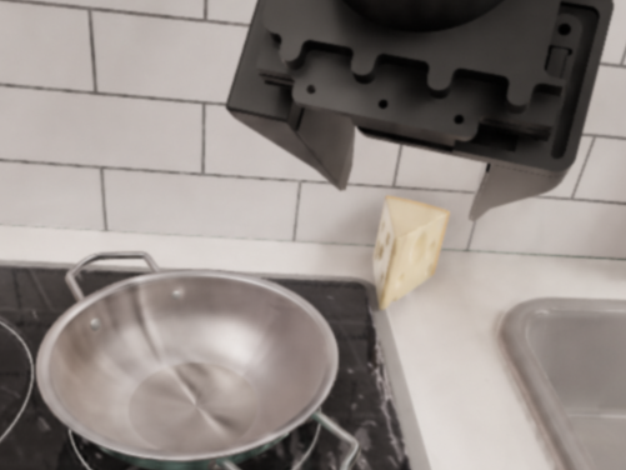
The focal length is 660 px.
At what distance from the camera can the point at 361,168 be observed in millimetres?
341

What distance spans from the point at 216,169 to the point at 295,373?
13.0 centimetres

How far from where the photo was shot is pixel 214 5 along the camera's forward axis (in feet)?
0.972

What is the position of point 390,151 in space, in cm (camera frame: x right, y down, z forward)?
(4.0, -4.2, 33.7)

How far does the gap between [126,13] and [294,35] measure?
0.488 ft

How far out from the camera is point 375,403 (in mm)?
251

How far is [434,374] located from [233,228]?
137 mm

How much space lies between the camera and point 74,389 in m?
0.225

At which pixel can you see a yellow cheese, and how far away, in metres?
(399, 226), 0.297 metres

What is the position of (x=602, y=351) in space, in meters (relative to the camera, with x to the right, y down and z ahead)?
(0.152, 0.061, 0.335)

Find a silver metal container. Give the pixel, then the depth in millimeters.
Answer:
(176, 396), 243 millimeters

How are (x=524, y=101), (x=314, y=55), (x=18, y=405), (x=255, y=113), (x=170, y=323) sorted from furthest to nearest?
(x=170, y=323) → (x=18, y=405) → (x=255, y=113) → (x=314, y=55) → (x=524, y=101)

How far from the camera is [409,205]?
328mm

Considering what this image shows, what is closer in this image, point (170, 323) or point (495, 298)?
point (170, 323)

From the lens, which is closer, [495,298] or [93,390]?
[93,390]

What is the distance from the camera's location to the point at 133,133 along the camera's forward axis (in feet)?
1.059

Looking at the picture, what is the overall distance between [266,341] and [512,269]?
164 mm

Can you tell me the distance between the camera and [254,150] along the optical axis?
33.2 cm

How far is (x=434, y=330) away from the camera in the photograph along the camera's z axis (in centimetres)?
30.3
